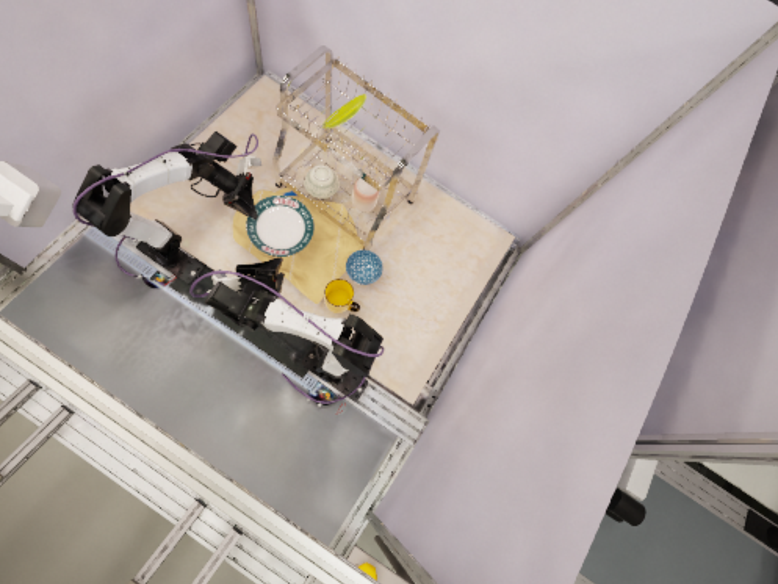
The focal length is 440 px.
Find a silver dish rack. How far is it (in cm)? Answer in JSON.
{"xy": [431, 133], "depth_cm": 115.9}
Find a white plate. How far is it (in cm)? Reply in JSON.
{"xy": [273, 234], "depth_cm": 129.5}
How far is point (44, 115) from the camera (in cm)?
106.3
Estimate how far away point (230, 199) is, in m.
1.207
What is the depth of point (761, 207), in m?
0.867
